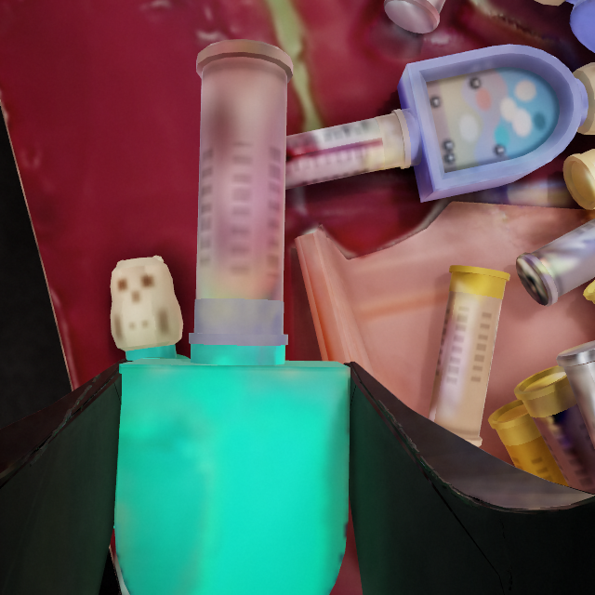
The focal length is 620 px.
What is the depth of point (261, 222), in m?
0.14
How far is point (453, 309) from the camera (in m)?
0.24
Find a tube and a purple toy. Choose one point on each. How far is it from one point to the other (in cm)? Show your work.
Tube: at (567, 262), depth ~ 23.5 cm
Purple toy: at (458, 101), depth ~ 23.8 cm
Gap in the image plane ~ 7.4 cm
Depth gap = 23.8 - 23.5 = 0.3 cm
Distance = sqrt(gap in the image plane**2 + depth gap**2) = sqrt(7.4**2 + 0.3**2) = 7.4 cm
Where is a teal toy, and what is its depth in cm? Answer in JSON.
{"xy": [252, 416], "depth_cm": 13.2}
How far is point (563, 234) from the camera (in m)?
0.26
